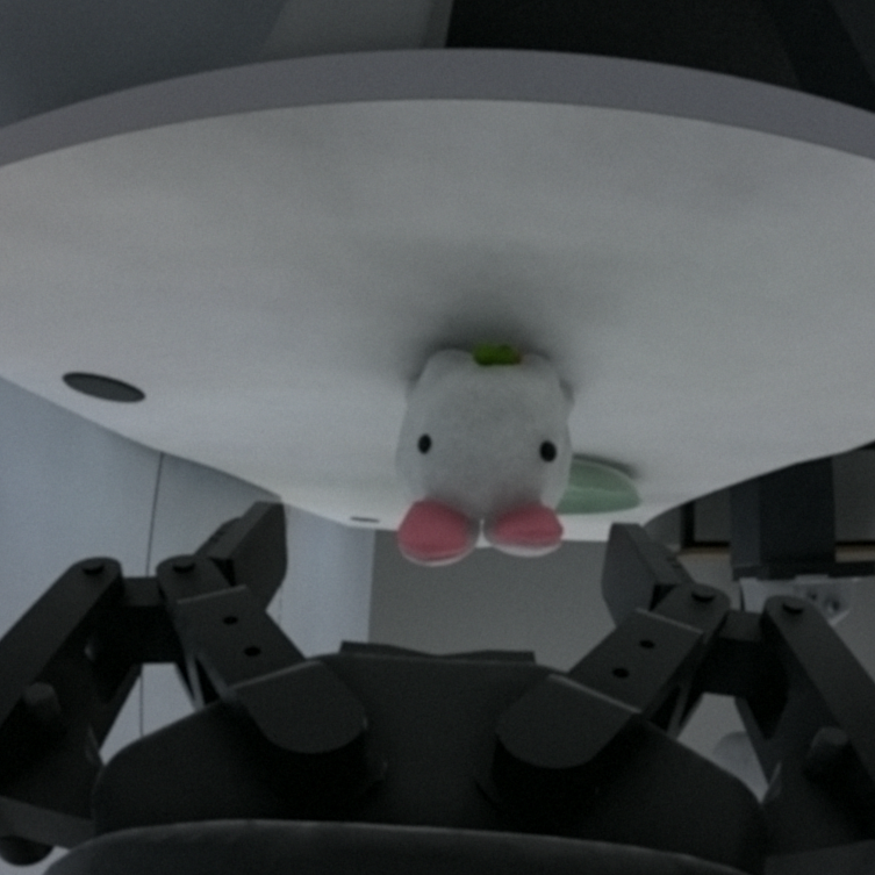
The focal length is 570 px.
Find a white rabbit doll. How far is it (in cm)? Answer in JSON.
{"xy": [478, 480], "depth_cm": 19.2}
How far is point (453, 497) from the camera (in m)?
0.200
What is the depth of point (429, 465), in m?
0.200
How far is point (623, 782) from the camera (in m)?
0.059
